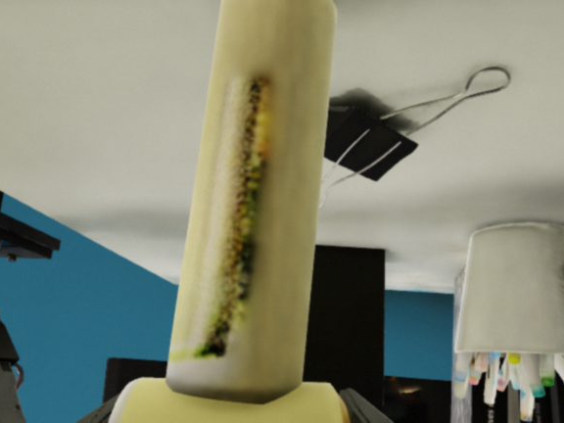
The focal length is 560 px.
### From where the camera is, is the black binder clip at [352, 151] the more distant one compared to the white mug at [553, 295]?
No.

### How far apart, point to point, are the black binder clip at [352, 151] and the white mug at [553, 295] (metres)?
0.235 metres.

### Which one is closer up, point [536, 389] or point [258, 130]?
Point [258, 130].

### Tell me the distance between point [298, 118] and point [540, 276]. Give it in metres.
0.347 metres.

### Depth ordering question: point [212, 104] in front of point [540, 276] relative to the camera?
Yes.

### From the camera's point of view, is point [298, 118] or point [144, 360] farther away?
Point [144, 360].

